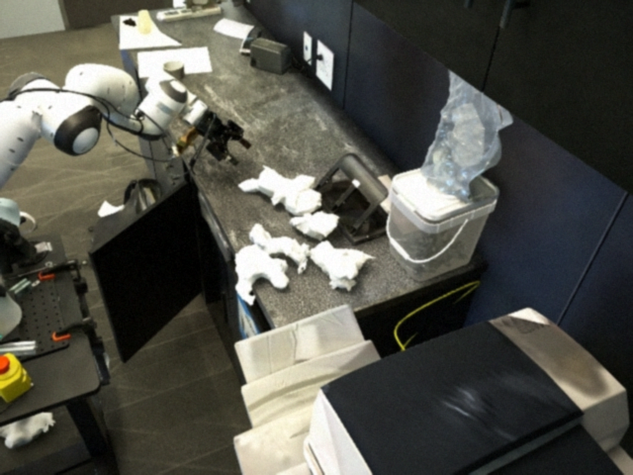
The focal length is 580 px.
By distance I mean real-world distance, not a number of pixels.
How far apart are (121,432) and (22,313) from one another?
0.804 meters

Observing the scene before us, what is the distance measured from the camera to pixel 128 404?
2.199 metres

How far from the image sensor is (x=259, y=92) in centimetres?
226.2

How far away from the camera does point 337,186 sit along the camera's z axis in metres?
1.816

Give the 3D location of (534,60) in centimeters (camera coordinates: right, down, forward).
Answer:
(32.2, -26.1, 85.1)

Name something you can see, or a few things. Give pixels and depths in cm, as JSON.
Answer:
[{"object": "clear bucket", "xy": [451, 247], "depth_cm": 150.7}, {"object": "off-white stepped slabs", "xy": [321, 332], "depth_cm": 135.7}, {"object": "white crumpled paper", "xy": [267, 183], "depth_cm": 172.7}, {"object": "black cabinet door", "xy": [153, 284], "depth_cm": 219.0}, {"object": "clear plastic bag", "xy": [447, 160], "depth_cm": 140.6}]

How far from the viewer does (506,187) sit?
4.803 feet

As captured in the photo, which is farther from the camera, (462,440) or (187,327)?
(187,327)

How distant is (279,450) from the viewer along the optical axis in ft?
4.001

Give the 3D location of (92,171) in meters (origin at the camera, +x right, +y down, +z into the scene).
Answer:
(-1.265, -0.371, 3.253)

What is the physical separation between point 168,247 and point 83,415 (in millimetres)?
661

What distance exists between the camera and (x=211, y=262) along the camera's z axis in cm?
242.4

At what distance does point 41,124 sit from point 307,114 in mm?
1097

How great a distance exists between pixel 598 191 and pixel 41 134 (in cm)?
120.2

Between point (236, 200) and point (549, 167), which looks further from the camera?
point (236, 200)

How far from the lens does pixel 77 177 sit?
3208 millimetres

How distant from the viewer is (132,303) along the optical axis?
2119 millimetres

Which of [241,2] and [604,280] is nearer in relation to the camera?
[604,280]
